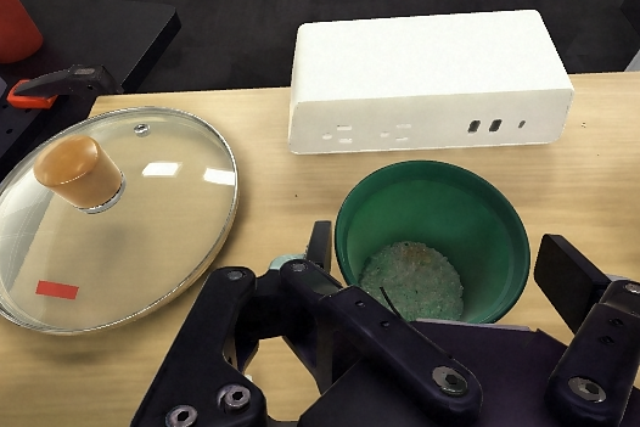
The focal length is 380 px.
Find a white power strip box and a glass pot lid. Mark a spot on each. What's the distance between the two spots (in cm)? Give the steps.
White power strip box: at (501, 54), depth ≈ 23.5 cm
Glass pot lid: at (93, 228), depth ≈ 22.3 cm
Gap across the image ≈ 27.1 cm
Depth gap = 23.5 - 22.3 = 1.2 cm
Straight-line distance = √(gap across the image² + depth gap²) = √(27.1² + 1.2²) = 27.1 cm
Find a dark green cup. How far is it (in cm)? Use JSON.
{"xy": [465, 198], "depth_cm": 16.9}
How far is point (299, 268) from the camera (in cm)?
11.6
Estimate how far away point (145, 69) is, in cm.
39.9
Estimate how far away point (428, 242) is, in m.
0.213
